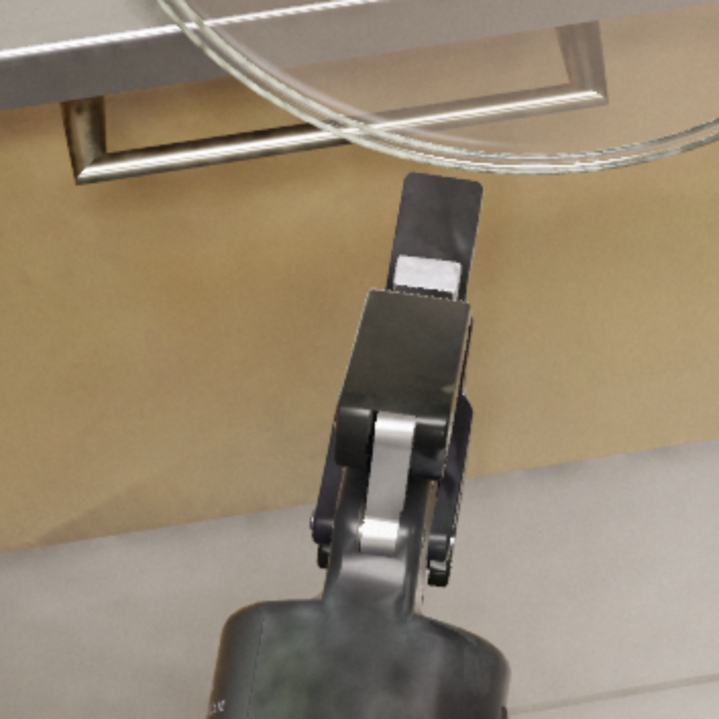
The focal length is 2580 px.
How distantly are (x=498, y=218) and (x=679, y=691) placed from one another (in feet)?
1.94

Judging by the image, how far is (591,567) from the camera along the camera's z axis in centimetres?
155.7

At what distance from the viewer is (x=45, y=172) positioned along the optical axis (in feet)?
2.94

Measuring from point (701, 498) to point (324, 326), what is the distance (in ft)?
1.66

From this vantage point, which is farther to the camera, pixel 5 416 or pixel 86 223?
pixel 5 416

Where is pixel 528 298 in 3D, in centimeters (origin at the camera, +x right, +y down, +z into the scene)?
(7.4, -2.7, 112.8)

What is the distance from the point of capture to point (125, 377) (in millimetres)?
1152

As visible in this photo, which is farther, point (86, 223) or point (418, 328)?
point (86, 223)

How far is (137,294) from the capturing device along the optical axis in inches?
40.95

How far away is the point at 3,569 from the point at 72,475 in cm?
28.4

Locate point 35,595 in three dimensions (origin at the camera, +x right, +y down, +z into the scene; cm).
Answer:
(-19.4, 14.1, 156.6)

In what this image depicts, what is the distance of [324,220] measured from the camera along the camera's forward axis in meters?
0.99

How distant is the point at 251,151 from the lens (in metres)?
0.81

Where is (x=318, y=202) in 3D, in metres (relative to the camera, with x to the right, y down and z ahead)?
(-0.015, -0.059, 0.967)

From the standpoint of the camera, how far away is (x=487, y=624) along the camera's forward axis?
155.0 cm

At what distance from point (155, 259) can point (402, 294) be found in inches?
13.90

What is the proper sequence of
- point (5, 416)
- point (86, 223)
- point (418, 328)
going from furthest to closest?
point (5, 416) → point (86, 223) → point (418, 328)

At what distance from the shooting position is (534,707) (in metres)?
1.53

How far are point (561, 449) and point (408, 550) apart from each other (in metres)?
0.79

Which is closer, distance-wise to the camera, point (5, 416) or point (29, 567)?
point (5, 416)

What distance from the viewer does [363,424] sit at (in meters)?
0.62

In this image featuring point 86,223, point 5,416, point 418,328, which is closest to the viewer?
point 418,328

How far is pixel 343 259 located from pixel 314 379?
174mm
